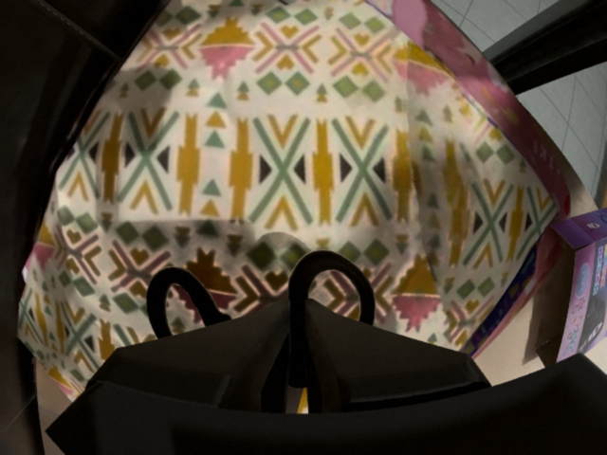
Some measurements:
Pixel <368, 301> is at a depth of 9.4 centimetres.
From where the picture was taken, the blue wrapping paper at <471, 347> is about 14.3 centimetres away.
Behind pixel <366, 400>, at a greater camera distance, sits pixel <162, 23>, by 8.6 centimetres.
